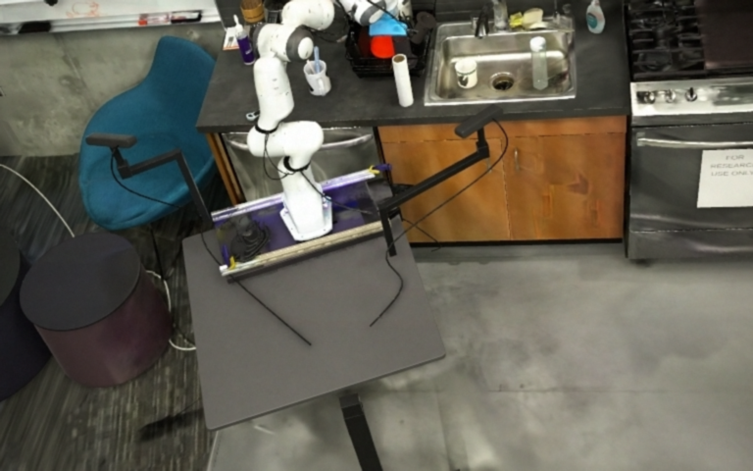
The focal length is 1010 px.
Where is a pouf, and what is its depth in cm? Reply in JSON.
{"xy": [131, 323], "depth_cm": 406.6}
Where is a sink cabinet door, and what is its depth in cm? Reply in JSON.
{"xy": [588, 173], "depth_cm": 388.0}
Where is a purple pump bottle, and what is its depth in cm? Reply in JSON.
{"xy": [246, 53], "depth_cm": 404.1}
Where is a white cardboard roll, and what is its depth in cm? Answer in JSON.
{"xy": [404, 72], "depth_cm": 365.1}
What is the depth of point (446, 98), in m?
3.937
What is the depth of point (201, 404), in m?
4.095
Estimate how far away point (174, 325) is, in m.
4.389
